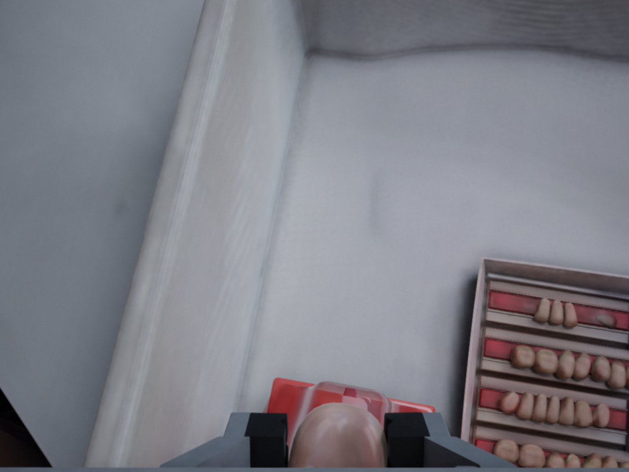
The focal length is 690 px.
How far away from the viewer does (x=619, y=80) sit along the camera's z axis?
13.15 inches

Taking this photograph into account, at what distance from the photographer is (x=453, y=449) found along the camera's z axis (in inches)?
6.16

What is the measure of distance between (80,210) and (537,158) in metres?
0.213

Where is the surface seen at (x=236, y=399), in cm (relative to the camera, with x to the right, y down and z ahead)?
(-3.2, 6.7, 28.7)

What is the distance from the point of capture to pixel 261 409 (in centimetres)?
28.8

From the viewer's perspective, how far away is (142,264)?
0.660 feet

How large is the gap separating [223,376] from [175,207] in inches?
3.38

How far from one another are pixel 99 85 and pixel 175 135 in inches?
5.90

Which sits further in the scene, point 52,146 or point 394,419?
point 52,146

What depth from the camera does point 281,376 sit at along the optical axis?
0.292 meters

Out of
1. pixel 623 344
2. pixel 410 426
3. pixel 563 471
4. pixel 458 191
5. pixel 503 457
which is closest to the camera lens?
pixel 563 471

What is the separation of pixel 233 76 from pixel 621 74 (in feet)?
0.664

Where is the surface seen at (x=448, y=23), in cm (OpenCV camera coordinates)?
(6.3, -10.0, 32.6)

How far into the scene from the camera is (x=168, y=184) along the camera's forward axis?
209 mm

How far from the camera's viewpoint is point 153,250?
0.203 m

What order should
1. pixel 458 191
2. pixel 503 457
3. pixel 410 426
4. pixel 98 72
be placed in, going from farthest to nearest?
pixel 98 72, pixel 458 191, pixel 503 457, pixel 410 426

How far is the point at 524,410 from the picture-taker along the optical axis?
0.277 m

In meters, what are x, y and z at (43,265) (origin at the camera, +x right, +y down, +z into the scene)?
(-0.121, 0.013, 0.314)

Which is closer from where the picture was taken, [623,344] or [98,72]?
[623,344]

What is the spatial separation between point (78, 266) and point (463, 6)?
8.28 inches

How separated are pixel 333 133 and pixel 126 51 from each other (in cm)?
11.4

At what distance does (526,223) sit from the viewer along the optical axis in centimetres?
31.1
